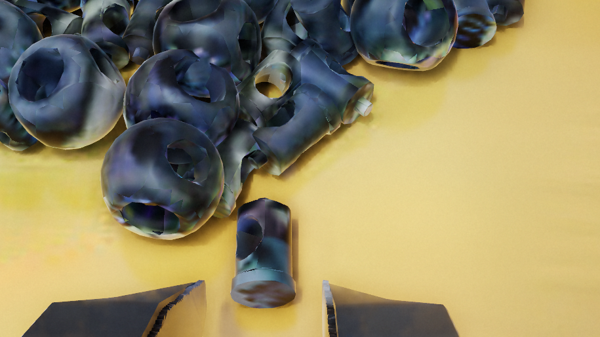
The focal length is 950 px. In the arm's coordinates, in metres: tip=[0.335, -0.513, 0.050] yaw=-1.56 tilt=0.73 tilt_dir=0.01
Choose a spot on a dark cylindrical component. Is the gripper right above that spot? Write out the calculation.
Dark cylindrical component: at (269, 233)
Going straight down, the gripper lands at: (267, 326)
Gap right in the picture: about 0.001 m
Gap up in the picture: about 0.010 m
Picture right, in the arm's axes = (cos(yaw), sin(yaw)) = (cos(-1.56), sin(-1.56)) = (0.011, -1.000)
Picture up, in the arm's axes = (-sin(yaw), cos(yaw)) = (1.000, 0.011)
Move = gap right * picture right + gap up * picture up = 0.001 * (0.011, -1.000) + 0.010 * (1.000, 0.011) = (0.010, -0.001) m
Target = tip + move = (0.335, -0.513) + (0.010, -0.001) = (0.345, -0.514) m
Distance to move = sqrt(0.010^2 + (-0.001)^2) = 0.010 m
Lined up (within 0.02 m)? 0.010 < 0.02, so yes
